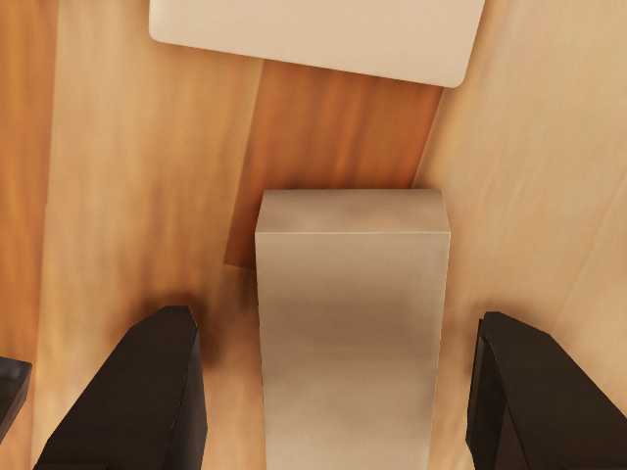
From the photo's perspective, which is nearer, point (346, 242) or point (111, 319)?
point (346, 242)

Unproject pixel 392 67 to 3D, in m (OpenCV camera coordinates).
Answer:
(0.011, -0.023, 0.102)

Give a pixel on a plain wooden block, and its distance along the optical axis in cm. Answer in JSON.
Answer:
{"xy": [335, 398], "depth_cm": 12.4}

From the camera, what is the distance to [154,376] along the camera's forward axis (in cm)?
10.9

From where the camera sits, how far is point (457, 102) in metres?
0.115

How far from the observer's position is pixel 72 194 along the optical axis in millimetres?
124

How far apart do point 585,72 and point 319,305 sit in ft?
0.176

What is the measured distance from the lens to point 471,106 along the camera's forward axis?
0.116 meters

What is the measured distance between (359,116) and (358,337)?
3.5 cm

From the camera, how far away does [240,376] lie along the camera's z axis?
143 millimetres

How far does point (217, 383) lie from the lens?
0.471 ft

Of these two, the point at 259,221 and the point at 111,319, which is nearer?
the point at 259,221

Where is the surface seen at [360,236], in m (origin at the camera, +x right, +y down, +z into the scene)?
(0.007, 0.000, 0.109)

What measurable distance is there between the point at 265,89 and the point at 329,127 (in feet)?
0.038

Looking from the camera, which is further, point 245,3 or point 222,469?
point 222,469

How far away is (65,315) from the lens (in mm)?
136

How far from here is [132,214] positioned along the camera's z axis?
126 millimetres

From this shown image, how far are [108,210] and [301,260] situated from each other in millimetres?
37
